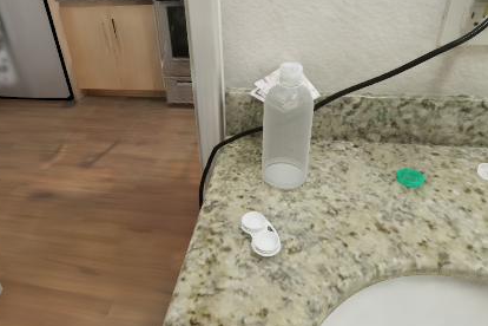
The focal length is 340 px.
The real width of the clear plastic bottle at (287, 110) is roughly 2.3 in.
The scene depth at the clear plastic bottle at (287, 110) is 15.5 in.
